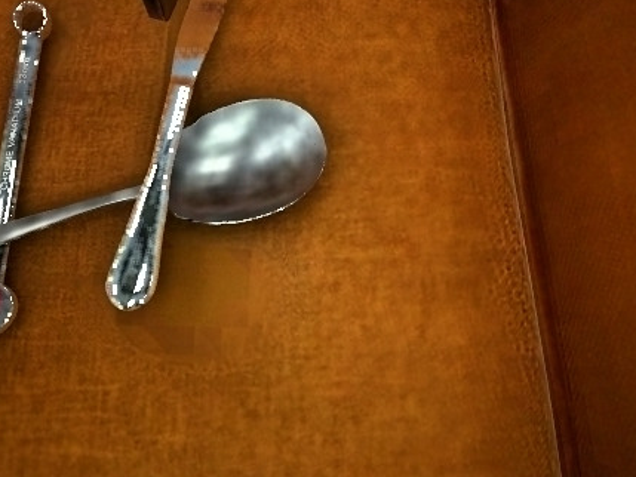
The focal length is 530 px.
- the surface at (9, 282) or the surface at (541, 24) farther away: the surface at (541, 24)
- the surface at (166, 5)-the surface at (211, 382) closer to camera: the surface at (166, 5)
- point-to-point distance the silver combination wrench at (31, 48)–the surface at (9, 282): 12.1 cm
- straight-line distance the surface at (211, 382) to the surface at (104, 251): 8.2 cm
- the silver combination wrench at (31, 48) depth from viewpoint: 26.5 cm
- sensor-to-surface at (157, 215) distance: 23.3 cm
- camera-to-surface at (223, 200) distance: 25.2 cm
